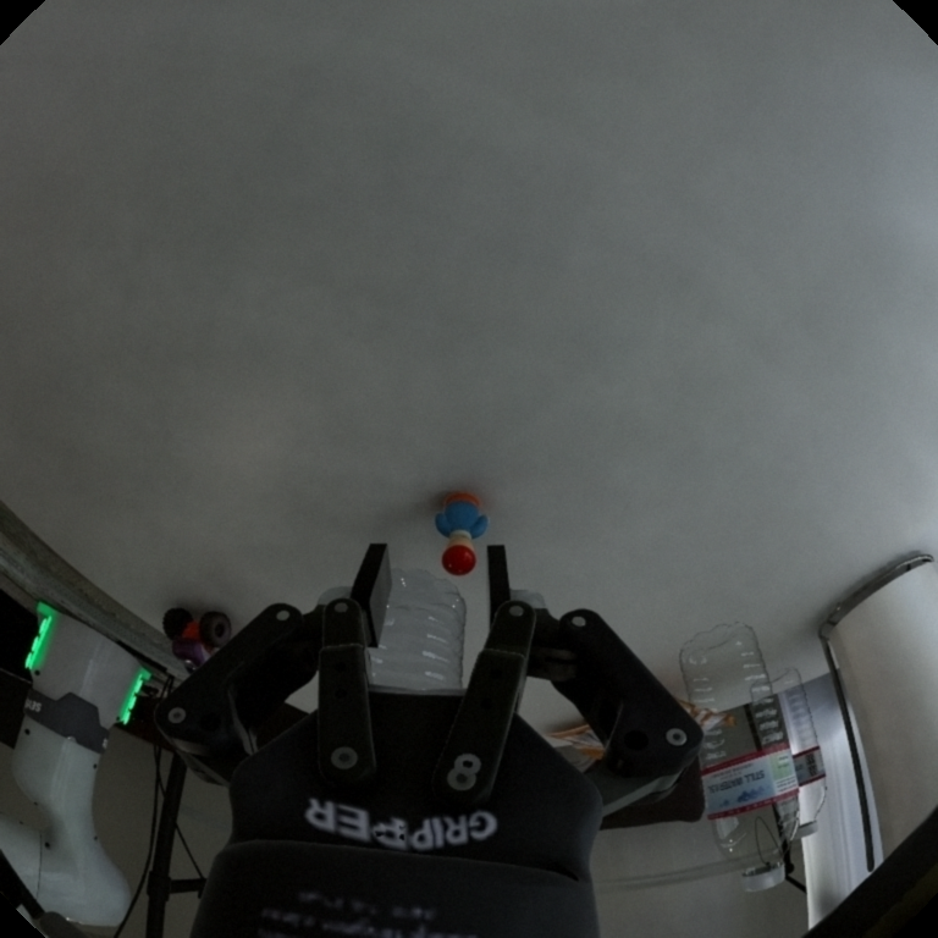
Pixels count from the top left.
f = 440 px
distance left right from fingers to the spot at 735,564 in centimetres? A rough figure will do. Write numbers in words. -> seventeen centimetres to the right
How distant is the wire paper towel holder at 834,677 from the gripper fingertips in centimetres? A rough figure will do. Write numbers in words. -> thirty-eight centimetres
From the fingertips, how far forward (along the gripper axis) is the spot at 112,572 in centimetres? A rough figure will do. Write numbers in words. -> six centimetres
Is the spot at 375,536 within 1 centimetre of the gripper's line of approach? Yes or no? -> no
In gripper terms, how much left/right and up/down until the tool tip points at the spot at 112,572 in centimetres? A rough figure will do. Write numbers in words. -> twenty-seven centimetres to the left / seven centimetres down
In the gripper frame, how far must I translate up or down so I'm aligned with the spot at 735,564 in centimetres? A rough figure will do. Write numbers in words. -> three centimetres down
